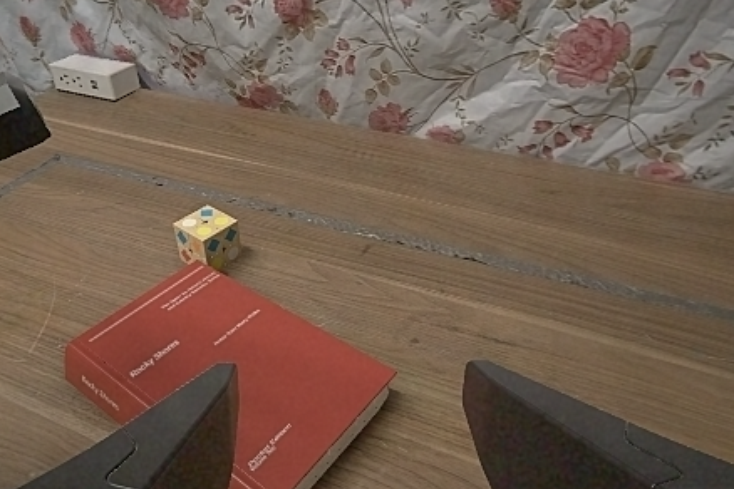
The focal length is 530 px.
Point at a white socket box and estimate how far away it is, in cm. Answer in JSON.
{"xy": [91, 71], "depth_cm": 91.9}
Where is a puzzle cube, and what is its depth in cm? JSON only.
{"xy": [213, 231], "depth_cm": 55.1}
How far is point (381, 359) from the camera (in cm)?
48.3
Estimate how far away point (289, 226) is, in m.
0.642
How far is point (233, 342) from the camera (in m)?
0.451
